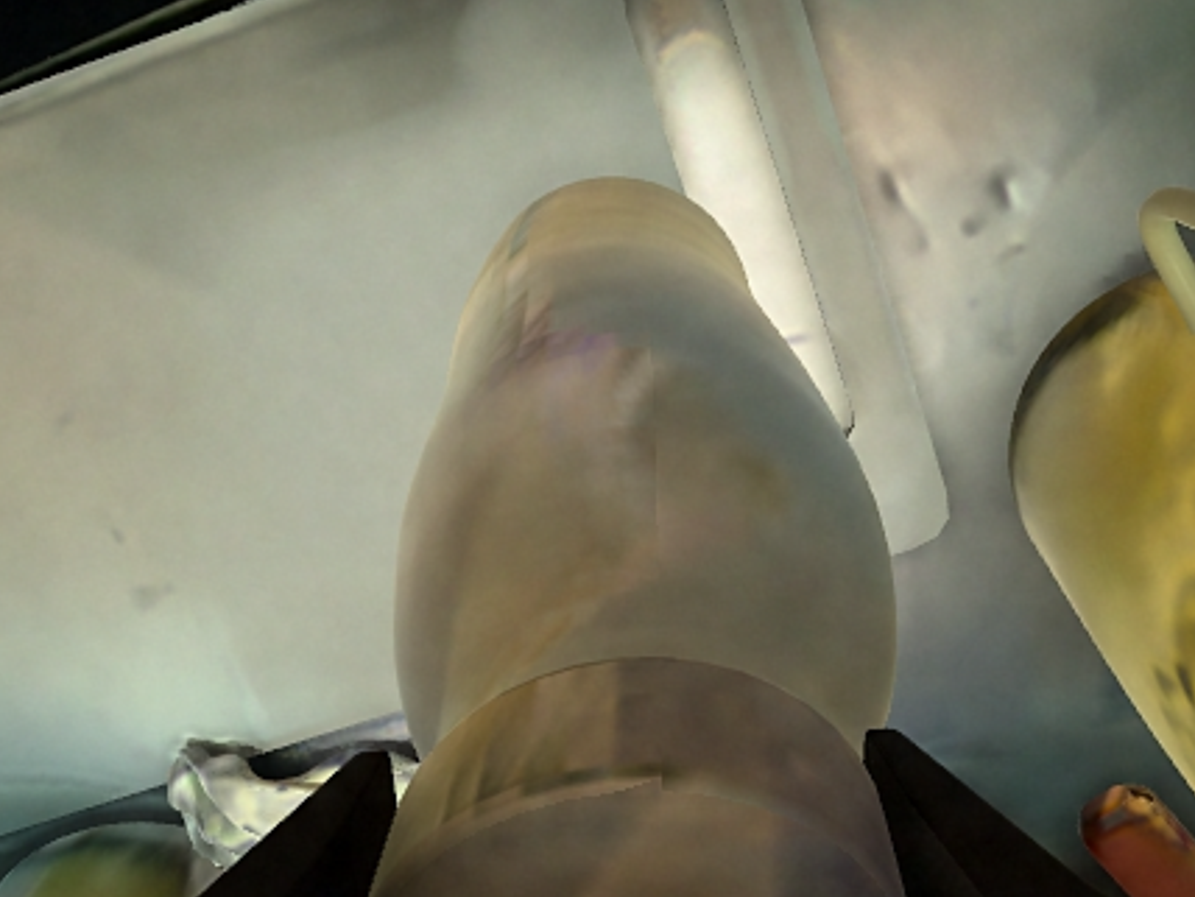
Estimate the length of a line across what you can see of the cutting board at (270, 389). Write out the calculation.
Real size ≈ 19.9 cm
Endpoints: (154, 39), (379, 715)
Size in pixels = √((379 - 154)² + (715 - 39)²) = 712 px
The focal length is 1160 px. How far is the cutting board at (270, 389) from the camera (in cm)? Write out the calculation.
Distance from the camera = focal length · real size / size in pixels = 1160 · 19.9 / 712 = 32.4 cm
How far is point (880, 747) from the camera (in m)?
0.10
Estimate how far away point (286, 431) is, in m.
0.32
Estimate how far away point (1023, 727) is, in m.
0.37
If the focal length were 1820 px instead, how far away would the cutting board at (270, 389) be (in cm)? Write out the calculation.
Distance from the camera = focal length · real size / size in pixels = 1820 · 19.9 / 712 = 50.9 cm
